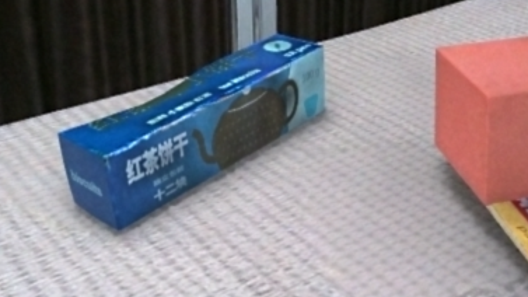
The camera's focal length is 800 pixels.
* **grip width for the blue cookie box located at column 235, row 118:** 66 mm
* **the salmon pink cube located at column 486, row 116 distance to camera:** 437 mm
